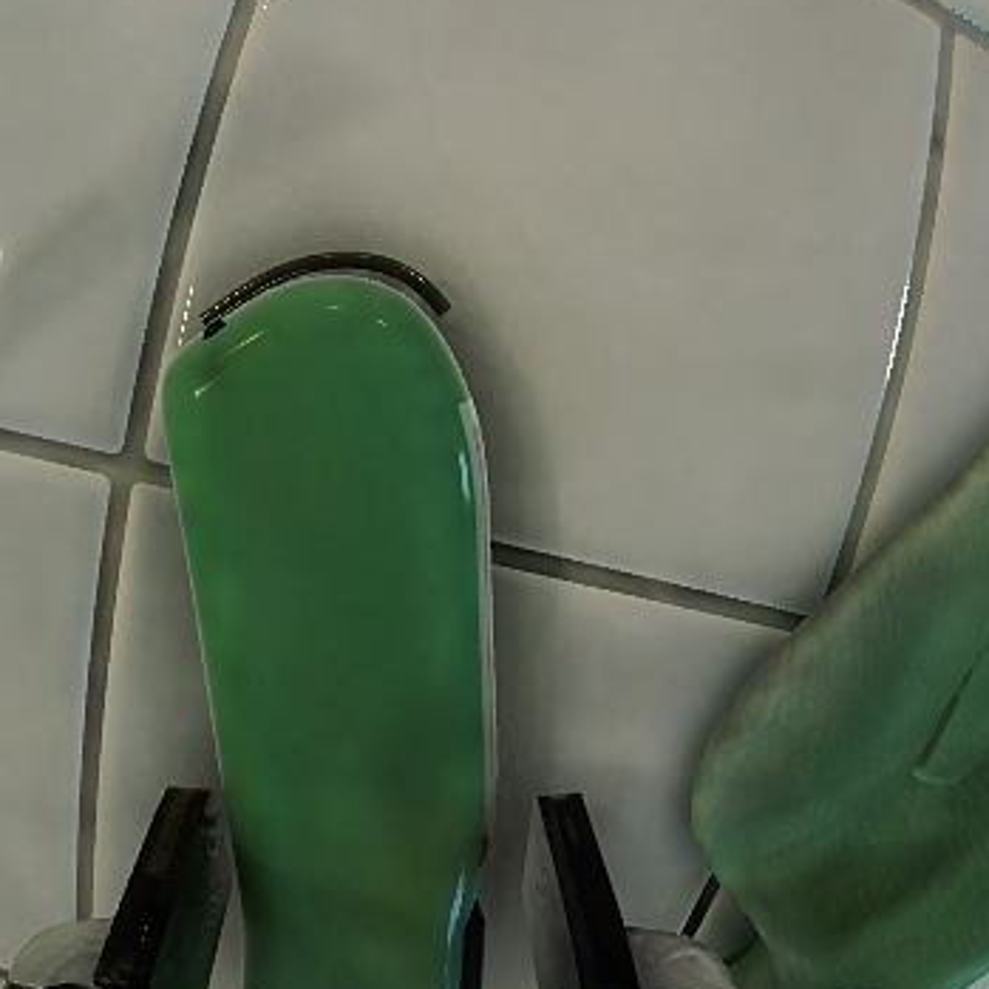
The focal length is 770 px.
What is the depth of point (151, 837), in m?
0.093
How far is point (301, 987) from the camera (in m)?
0.102
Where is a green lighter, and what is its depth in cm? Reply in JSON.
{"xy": [321, 630], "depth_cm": 8.8}
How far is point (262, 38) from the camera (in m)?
0.093
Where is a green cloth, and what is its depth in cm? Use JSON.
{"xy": [828, 786], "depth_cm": 11.3}
